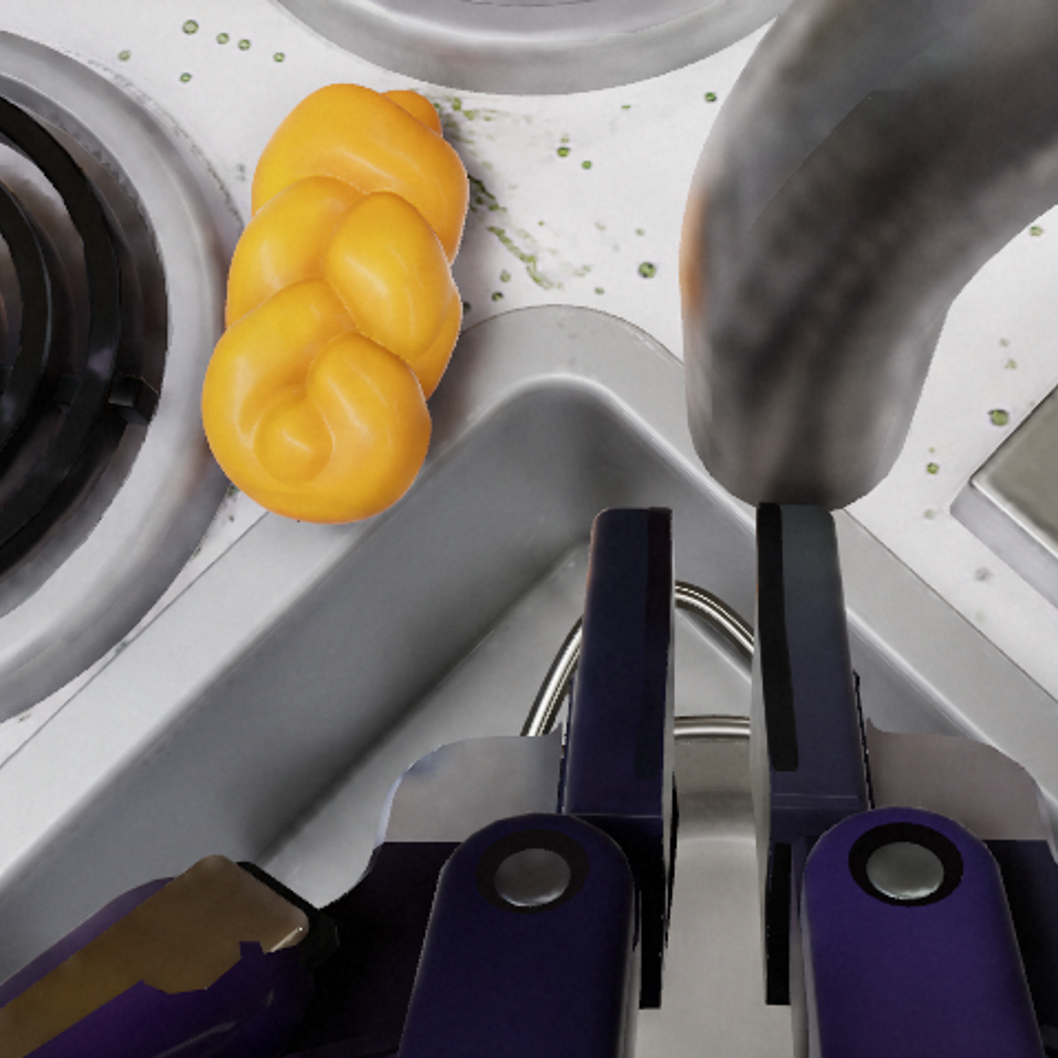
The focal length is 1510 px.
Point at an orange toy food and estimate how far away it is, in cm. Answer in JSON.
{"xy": [338, 439], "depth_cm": 23.5}
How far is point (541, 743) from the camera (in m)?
0.107
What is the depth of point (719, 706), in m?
0.312
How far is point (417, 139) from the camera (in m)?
0.253
